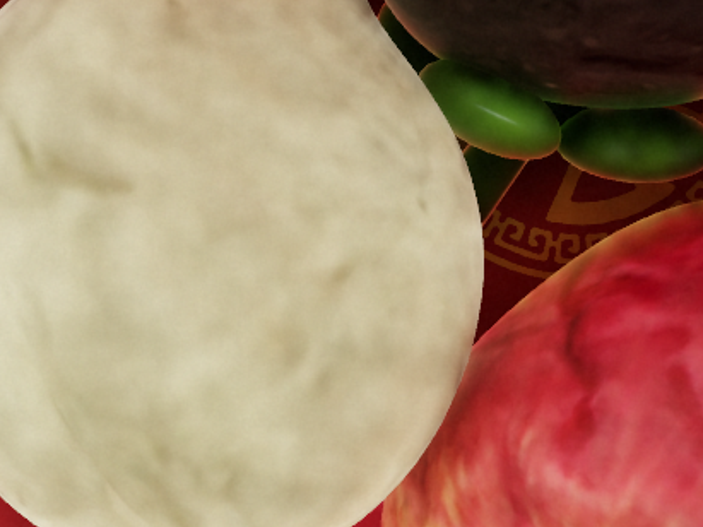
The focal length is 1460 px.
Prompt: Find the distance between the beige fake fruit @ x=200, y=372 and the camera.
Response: 140mm

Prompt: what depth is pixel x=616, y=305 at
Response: 155mm

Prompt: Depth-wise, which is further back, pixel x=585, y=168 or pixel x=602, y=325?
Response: pixel x=585, y=168

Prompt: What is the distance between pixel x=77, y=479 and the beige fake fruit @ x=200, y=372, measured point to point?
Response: 21mm

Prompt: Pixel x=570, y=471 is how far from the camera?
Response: 147mm

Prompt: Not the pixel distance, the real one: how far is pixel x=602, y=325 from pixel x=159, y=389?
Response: 47mm

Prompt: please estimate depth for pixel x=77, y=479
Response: 150mm

